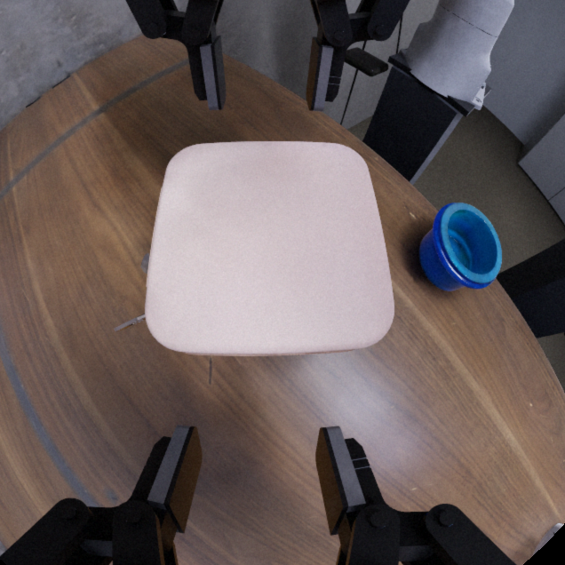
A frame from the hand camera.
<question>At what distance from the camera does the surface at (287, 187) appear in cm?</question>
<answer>approximately 11.1 centimetres</answer>
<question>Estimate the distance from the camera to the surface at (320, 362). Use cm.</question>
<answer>approximately 21.6 centimetres</answer>
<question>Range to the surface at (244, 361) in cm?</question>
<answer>approximately 21.3 centimetres</answer>
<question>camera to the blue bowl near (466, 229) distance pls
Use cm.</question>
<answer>approximately 22.9 centimetres</answer>
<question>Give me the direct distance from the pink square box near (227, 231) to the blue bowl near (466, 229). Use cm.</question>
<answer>approximately 24.3 centimetres</answer>
